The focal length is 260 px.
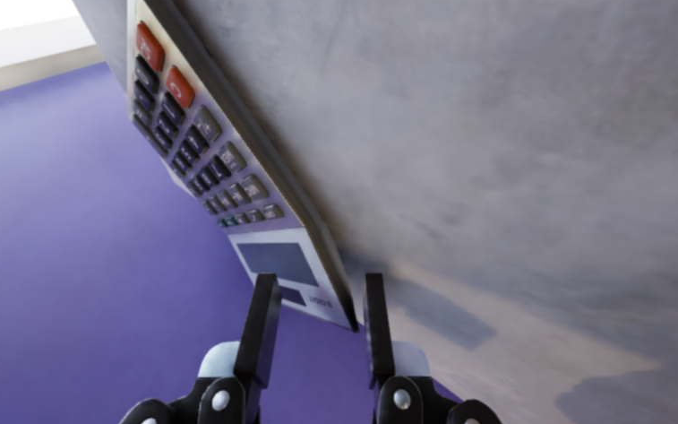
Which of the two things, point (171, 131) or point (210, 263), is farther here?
point (210, 263)

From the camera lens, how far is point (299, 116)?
0.082m

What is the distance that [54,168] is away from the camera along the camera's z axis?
262 mm

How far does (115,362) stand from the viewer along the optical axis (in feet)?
0.576

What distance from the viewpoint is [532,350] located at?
0.299 ft

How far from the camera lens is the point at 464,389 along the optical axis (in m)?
0.148

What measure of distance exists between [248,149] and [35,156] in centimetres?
34.1

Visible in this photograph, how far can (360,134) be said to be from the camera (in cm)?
7.3

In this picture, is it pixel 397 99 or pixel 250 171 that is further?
pixel 250 171

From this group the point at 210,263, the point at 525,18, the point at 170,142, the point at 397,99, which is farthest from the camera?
the point at 210,263

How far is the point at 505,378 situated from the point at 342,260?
88mm

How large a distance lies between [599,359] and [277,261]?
123mm

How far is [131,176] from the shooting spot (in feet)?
0.882

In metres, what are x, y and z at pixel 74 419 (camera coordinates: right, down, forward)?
(-0.161, 0.125, 0.157)

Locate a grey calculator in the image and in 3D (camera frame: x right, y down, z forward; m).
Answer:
(254, 173), at (-0.031, -0.014, 0.095)

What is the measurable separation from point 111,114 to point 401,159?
0.406 meters

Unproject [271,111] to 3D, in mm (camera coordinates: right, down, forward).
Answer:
(-23, -35, 89)

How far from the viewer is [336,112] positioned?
0.240 ft
